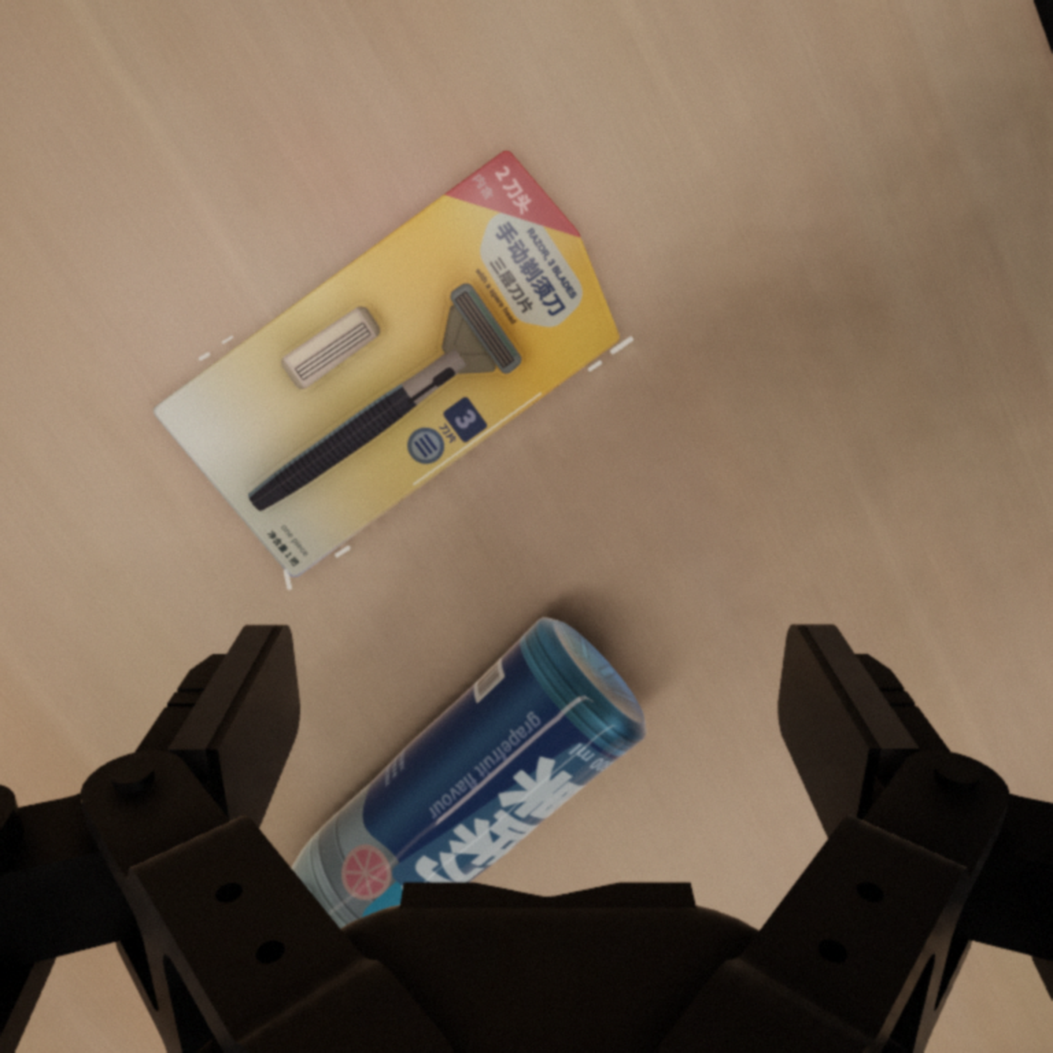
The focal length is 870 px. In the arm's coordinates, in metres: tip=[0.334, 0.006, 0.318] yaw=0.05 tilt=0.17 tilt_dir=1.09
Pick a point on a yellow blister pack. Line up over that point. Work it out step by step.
Yellow blister pack: pixel (481, 322)
Going straight down, the gripper lands at: (487, 450)
Offset right in the image ≈ -0.002 m
Offset up in the image ≈ 0.054 m
Image right, in the arm's axes = (cos(yaw), sin(yaw)) = (cos(0.05), sin(0.05)) = (0.999, 0.050)
Image up, in the arm's axes = (-sin(yaw), cos(yaw)) = (-0.050, 0.999)
Move = offset right × image right + offset up × image up = -0.002 × (0.999, 0.050) + 0.054 × (-0.050, 0.999) = (-0.005, 0.054) m
Target = tip + move = (0.334, 0.006) + (-0.005, 0.054) = (0.329, 0.060) m
Distance to move = √((-0.005)² + 0.054²) = 0.054 m
Lined up before moving (within 0.02 m)? 0.054 ≥ 0.02, so no
